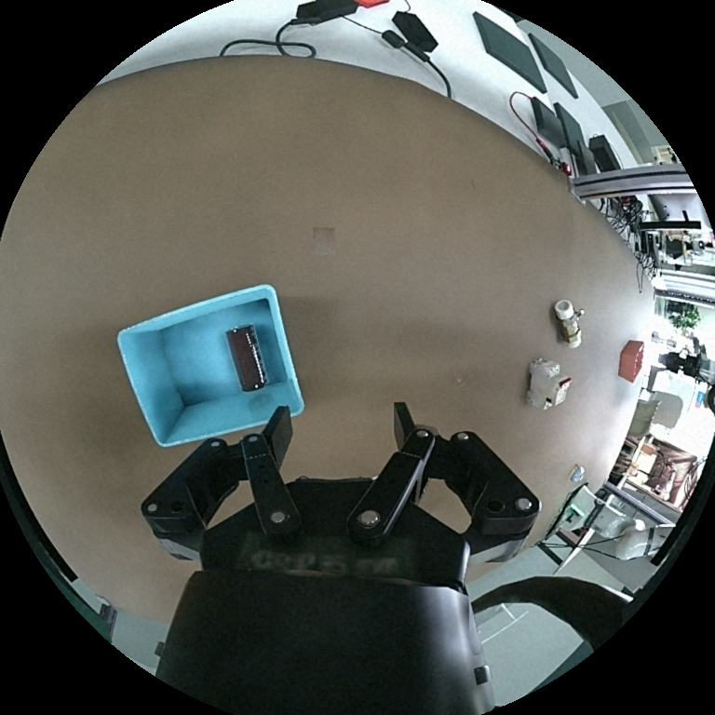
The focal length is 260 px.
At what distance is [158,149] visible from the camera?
0.162 meters

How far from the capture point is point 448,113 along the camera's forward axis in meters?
0.242

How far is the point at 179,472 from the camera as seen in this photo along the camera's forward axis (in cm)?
8.2

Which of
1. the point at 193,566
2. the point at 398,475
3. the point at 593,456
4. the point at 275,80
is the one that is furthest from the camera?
the point at 593,456

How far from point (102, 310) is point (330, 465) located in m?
0.336

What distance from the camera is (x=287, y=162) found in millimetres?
215

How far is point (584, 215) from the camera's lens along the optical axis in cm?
37.0

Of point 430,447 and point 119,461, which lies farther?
point 119,461

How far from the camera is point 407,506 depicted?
75 millimetres

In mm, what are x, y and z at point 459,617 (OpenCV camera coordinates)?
(19, 48, 28)

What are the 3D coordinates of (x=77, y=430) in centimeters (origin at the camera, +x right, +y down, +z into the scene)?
(-37.9, 9.9, 19.4)

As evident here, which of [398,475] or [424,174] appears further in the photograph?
[424,174]

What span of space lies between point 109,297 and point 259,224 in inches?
7.46

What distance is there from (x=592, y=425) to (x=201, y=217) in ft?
3.470

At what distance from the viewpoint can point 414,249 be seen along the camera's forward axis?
0.279 m

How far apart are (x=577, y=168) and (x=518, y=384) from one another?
59.0 centimetres

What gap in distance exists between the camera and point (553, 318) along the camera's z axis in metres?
0.384
